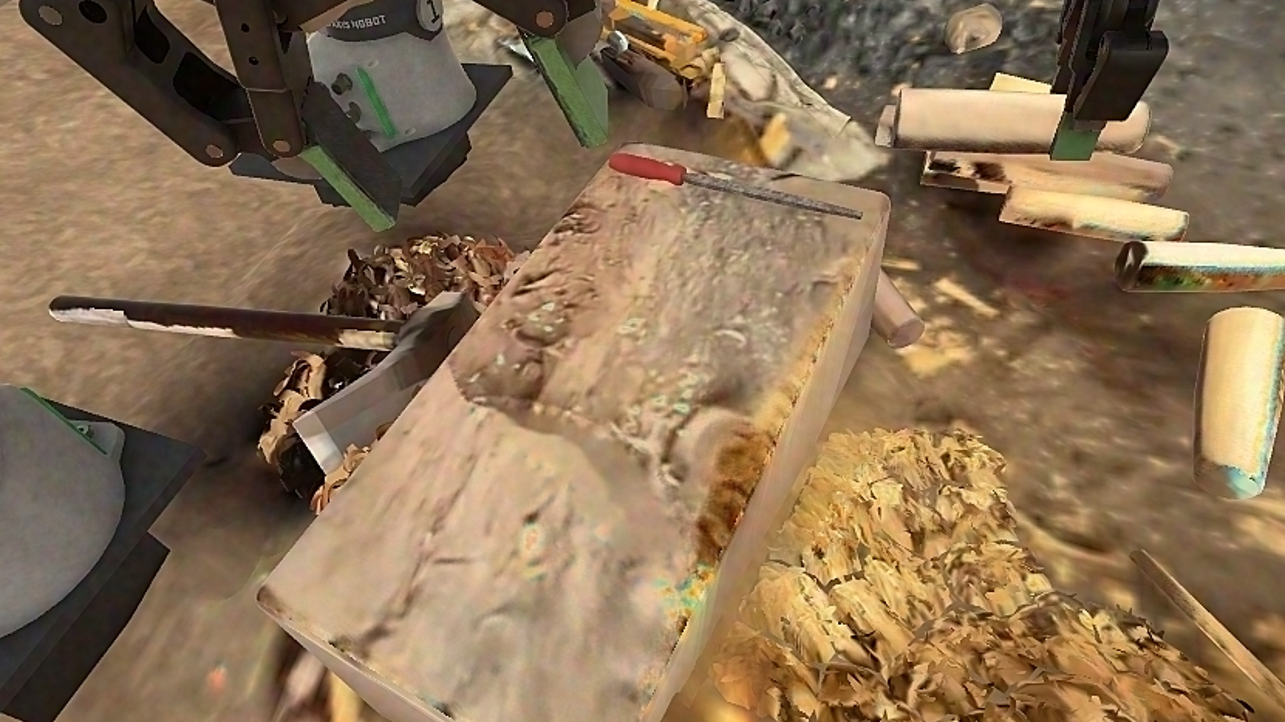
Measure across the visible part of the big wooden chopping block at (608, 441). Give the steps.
Physical size ≈ 24.0 cm
Opposite edges: (448, 355), (768, 528)
Apparent size = √((768 − 448)² + (528 − 355)²) = 364 px
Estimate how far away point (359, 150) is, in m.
0.232
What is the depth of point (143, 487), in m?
0.507
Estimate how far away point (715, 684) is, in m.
0.395
